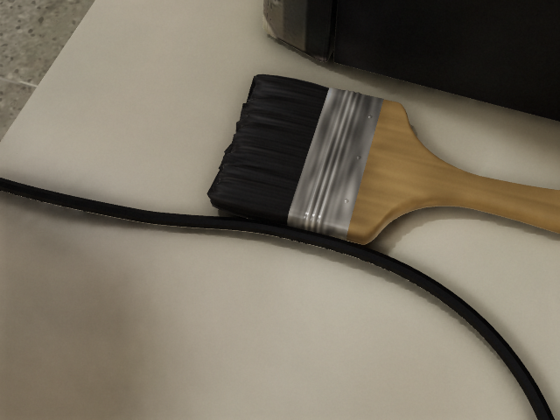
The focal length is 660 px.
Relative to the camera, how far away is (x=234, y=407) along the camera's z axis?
0.330 m

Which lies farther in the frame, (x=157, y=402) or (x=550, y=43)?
(x=550, y=43)

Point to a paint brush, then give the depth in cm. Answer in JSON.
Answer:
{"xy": [353, 193], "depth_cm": 36.7}

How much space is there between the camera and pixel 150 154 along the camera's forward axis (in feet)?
1.332

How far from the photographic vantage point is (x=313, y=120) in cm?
39.2

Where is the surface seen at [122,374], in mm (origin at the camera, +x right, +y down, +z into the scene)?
(-81, 85, 340)

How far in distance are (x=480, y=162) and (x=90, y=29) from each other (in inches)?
10.97

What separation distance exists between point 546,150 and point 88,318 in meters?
0.285

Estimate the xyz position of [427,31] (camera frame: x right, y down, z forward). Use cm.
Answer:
(8.6, -10.5, 38.4)

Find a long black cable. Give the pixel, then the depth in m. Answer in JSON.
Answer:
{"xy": [9, 185], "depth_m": 0.381}

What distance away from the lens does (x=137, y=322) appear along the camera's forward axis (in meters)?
0.354

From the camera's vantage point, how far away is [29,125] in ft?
1.378

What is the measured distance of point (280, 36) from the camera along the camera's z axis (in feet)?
1.440

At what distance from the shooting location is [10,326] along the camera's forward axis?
0.355 meters

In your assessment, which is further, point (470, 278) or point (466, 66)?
point (466, 66)

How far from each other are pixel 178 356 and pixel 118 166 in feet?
0.418

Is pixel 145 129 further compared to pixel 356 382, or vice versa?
pixel 145 129

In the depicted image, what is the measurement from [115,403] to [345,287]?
134mm

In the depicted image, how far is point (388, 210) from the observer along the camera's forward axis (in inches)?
14.27
